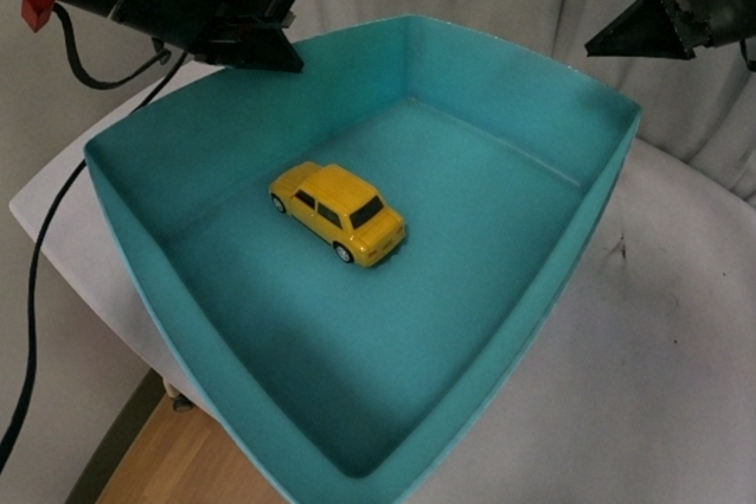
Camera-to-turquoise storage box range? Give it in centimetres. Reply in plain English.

Seen from the camera, the turquoise storage box lies at a depth of 20.3 centimetres.

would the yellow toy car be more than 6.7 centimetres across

no

